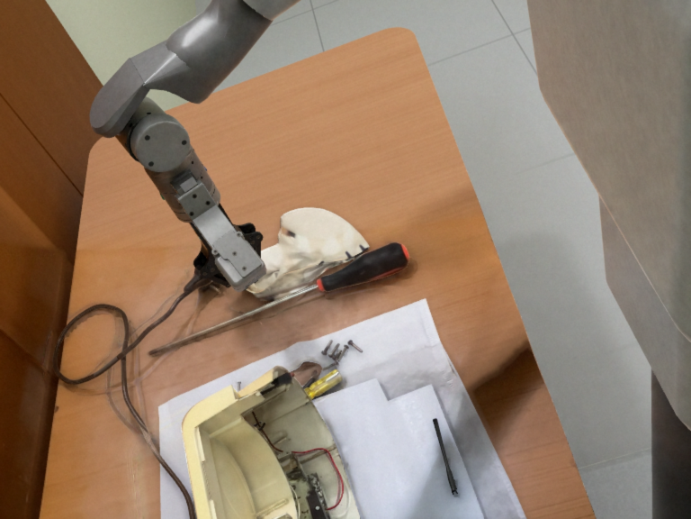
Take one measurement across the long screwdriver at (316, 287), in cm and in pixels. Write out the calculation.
True size ≈ 35.7 cm
Edges: (148, 352), (408, 252)
Size in pixels = √((408 − 148)² + (352 − 252)²) = 279 px
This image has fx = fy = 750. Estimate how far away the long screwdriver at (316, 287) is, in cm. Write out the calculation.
Depth = focal length × true size ÷ size in pixels = 750 × 35.7 ÷ 279 = 96.0 cm
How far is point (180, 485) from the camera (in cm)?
80.9
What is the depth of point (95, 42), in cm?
184.4
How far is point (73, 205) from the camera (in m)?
1.321
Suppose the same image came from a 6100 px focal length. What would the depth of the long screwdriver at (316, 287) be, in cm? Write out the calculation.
Depth = focal length × true size ÷ size in pixels = 6100 × 35.7 ÷ 279 = 780.5 cm
